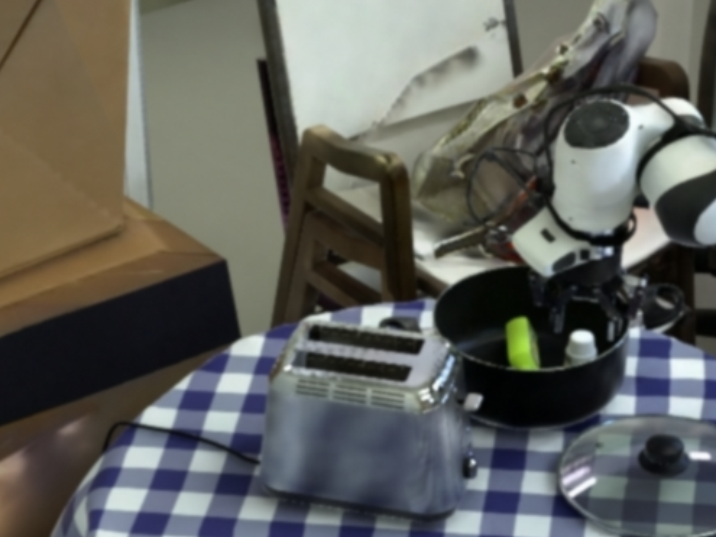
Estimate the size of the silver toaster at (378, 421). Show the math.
Actual span ~ 24.7 cm
Edges: (266, 406), (471, 434)
Span in pixels = sqrt((471 - 266)**2 + (434 - 406)**2) = 207 px
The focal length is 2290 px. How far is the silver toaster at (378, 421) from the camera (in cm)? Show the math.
Depth = focal length * actual span / span in pixels = 2290 * 24.7 / 207 = 273.3 cm
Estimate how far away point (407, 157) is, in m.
3.836
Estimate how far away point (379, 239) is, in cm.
339.1
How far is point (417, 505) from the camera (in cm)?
267.5
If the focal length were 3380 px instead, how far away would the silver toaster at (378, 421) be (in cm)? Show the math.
Depth = focal length * actual span / span in pixels = 3380 * 24.7 / 207 = 403.3 cm
